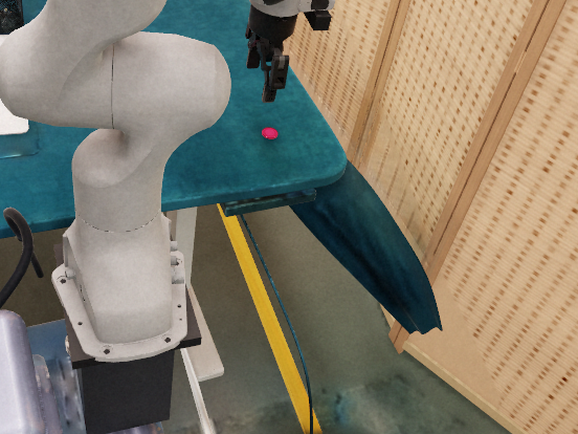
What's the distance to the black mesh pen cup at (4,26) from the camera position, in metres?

1.42

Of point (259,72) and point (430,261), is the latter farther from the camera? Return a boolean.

True

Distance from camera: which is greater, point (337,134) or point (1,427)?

point (337,134)

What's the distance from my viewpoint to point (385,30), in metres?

1.75

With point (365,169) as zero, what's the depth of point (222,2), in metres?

-0.39

